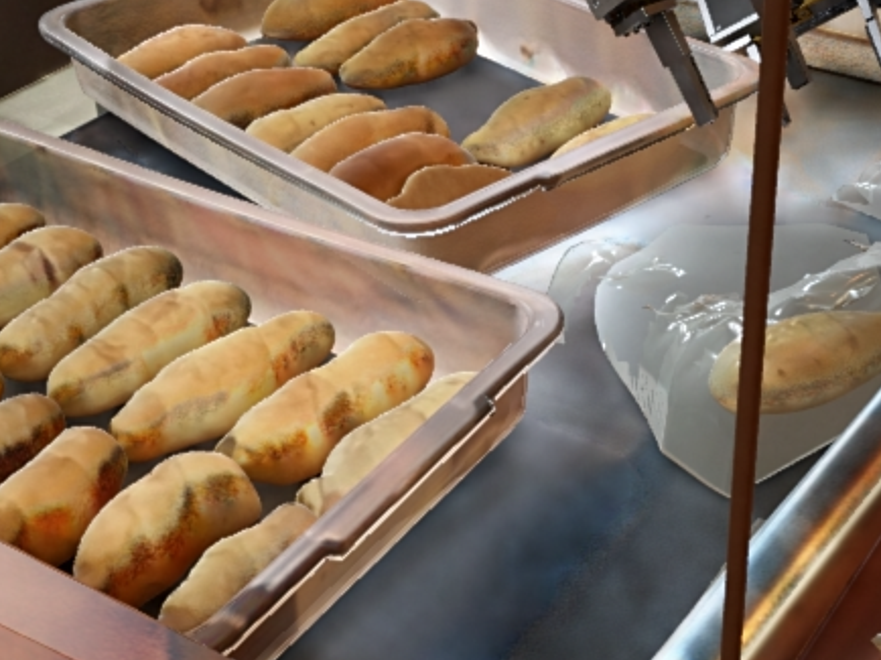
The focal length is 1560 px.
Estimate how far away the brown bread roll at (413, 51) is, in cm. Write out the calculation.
True size ≈ 12.7 cm
Edges: (339, 70), (477, 36)
Size in pixels = √((477 − 339)² + (70 − 36)²) = 142 px
Depth = focal length × true size / size in pixels = 1560 × 12.7 / 142 = 139.5 cm
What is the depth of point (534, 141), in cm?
119.2
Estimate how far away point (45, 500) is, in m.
0.816
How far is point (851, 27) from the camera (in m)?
1.353
